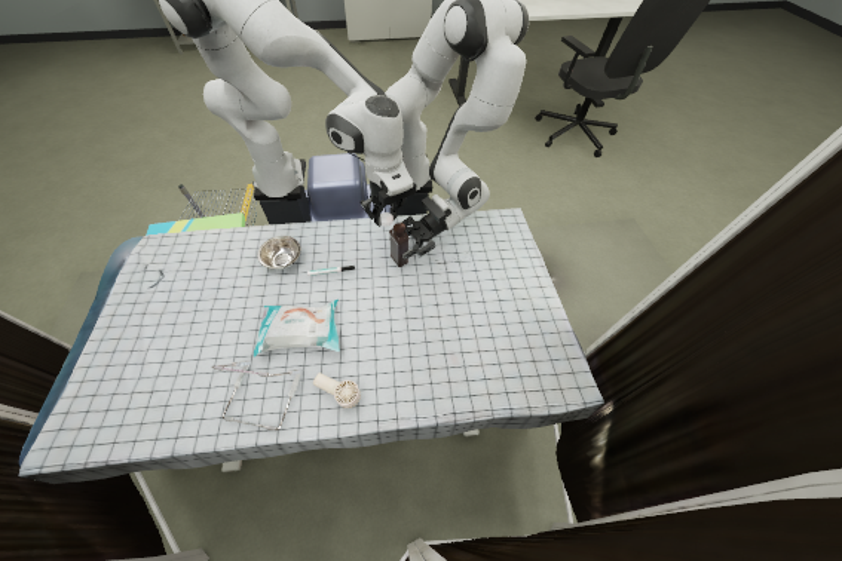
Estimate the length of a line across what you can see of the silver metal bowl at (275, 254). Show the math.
Actual size: about 13.1 cm
Edges: (260, 262), (298, 243)
Size in the image = sqrt((298 - 260)^2 + (262 - 243)^2) = 42 px
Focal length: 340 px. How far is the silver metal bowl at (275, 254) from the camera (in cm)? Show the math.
Distance = focal length * actual size / size in the image = 340 * 13.1 / 42 = 106.0 cm
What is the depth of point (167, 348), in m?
0.950
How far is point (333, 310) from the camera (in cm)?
100.0
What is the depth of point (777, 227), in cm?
56.0
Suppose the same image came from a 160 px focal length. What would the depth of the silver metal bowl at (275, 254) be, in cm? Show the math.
Distance = focal length * actual size / size in the image = 160 * 13.1 / 42 = 49.9 cm
